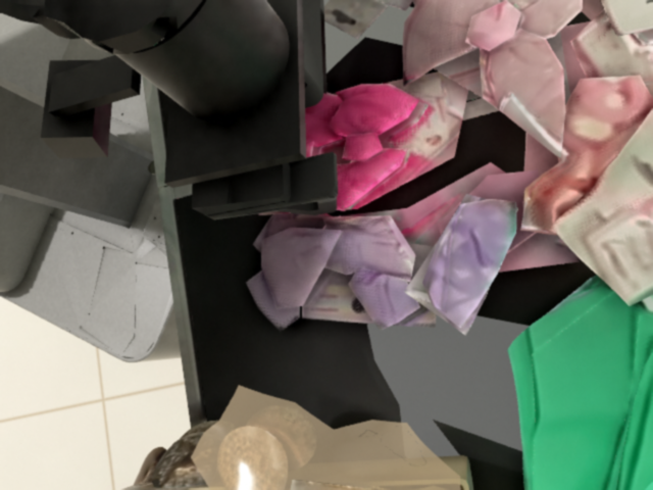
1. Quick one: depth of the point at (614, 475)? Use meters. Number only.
0.278
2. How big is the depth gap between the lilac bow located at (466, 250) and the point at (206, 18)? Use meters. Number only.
0.088
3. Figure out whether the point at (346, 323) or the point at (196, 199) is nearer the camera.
point at (196, 199)
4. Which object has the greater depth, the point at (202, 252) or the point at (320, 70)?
point at (202, 252)
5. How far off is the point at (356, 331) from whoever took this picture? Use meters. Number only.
0.340
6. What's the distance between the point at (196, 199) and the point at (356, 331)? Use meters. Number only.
0.128
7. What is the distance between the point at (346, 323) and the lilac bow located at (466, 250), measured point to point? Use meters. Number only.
0.090
